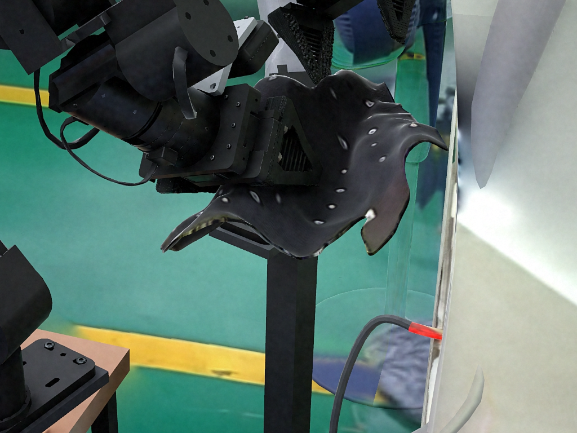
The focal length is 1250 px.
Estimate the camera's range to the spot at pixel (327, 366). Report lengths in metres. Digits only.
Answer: 2.32
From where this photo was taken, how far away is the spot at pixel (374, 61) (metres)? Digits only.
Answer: 1.96
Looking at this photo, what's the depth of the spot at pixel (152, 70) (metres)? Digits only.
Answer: 0.80
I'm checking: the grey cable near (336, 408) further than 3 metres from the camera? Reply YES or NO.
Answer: NO
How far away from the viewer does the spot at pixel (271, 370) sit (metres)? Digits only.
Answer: 1.51
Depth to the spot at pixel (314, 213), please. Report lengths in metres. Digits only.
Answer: 0.94
